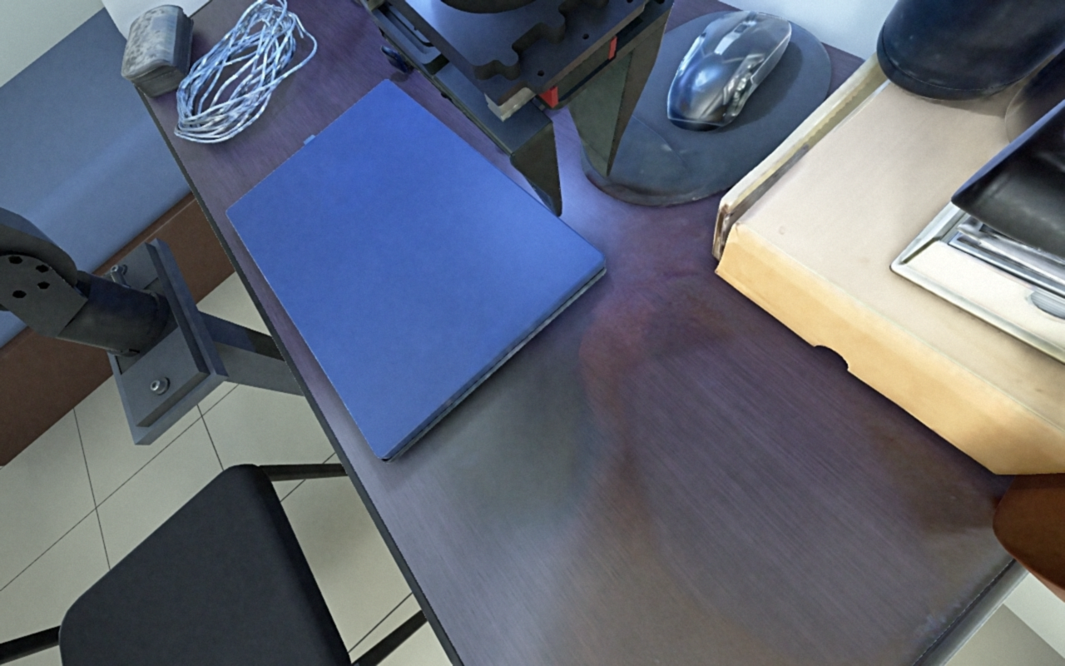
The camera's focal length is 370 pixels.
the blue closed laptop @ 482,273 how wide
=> 22.9 cm
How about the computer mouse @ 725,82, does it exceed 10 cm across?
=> Nope
